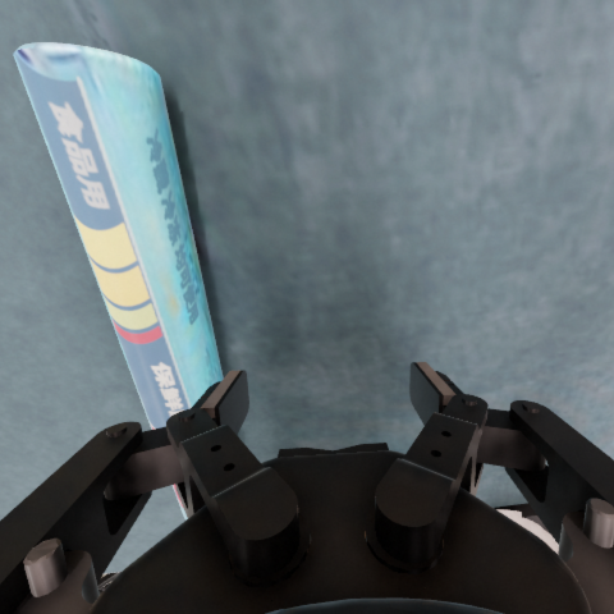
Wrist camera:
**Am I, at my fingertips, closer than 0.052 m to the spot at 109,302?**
No.

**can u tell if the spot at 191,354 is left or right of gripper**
Left for the spot at 191,354.

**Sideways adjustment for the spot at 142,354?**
For the spot at 142,354: 0.101 m left.

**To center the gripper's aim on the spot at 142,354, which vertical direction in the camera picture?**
Up in the wrist-cam view.

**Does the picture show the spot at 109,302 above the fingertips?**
Yes.

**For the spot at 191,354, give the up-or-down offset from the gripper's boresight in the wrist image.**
It's 0.006 m up.

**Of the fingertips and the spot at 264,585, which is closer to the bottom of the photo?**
The spot at 264,585 is nearer the bottom of the photo than the fingertips.

